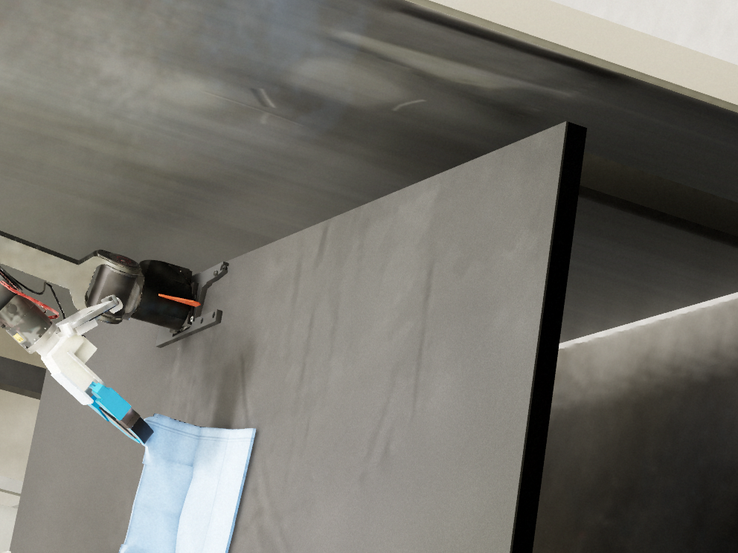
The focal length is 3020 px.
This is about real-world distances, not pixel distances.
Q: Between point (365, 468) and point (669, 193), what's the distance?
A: Approximately 1.8 feet
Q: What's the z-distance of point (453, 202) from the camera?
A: Approximately 13.0 feet
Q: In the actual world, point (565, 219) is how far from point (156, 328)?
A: Approximately 4.1 feet
